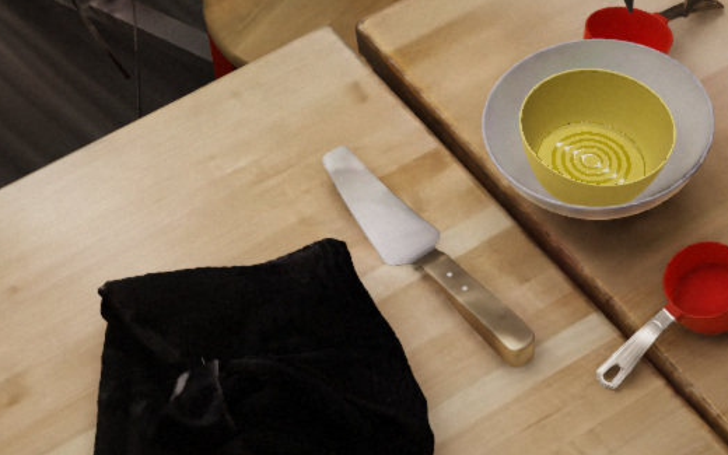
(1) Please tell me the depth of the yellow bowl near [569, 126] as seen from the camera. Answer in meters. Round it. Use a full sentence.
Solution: In this image, the depth of the yellow bowl near [569, 126] is roughly 1.3 m.
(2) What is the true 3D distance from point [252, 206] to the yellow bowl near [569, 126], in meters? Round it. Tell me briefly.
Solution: Straight-line distance, point [252, 206] to the yellow bowl near [569, 126]: 0.3 m.
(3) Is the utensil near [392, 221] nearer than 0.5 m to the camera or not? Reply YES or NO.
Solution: NO
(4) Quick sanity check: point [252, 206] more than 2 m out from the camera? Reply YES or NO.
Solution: NO
